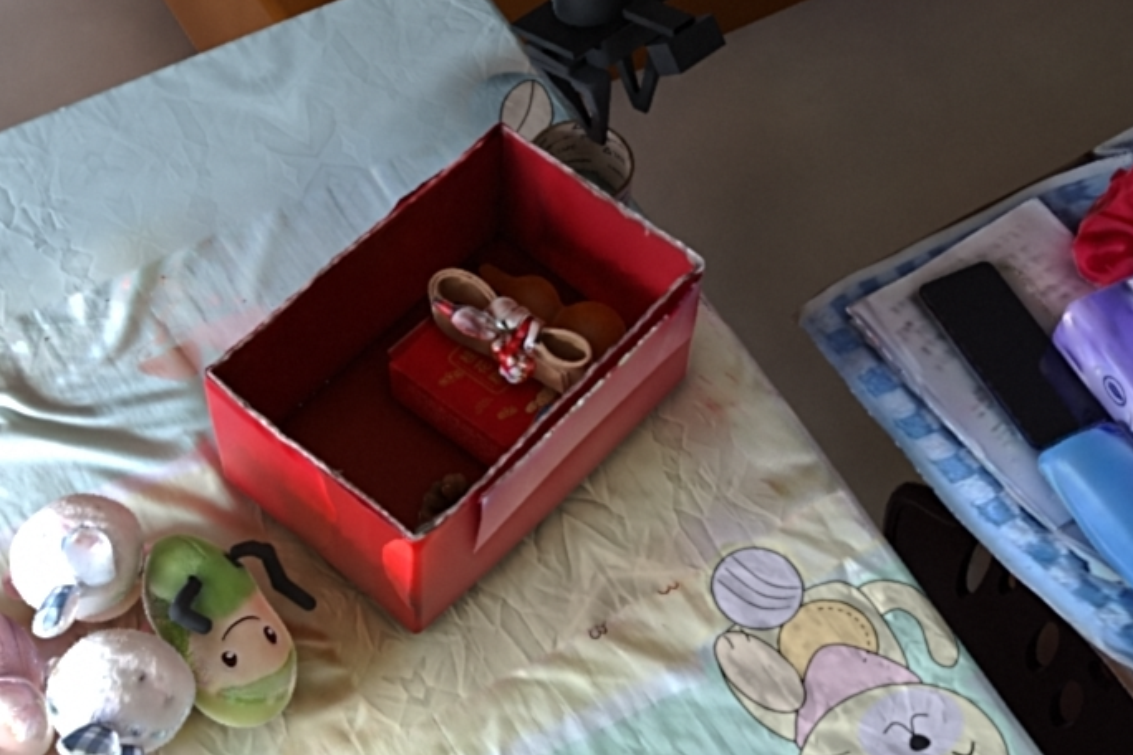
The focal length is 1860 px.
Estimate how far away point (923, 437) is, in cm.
130.9
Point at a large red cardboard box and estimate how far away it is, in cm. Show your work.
Position in the image: (375, 471)
Opposite edges: (288, 529), (617, 200)
Size in pixels = sqrt((617 - 288)**2 + (529 - 200)**2) = 465 px
True size ~ 30.5 cm
Depth = focal length * true size / size in pixels = 1860 * 30.5 / 465 = 122.0 cm
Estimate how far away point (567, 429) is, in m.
1.148
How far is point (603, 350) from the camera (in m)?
1.253
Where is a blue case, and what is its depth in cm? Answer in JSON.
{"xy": [1130, 484], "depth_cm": 125.8}
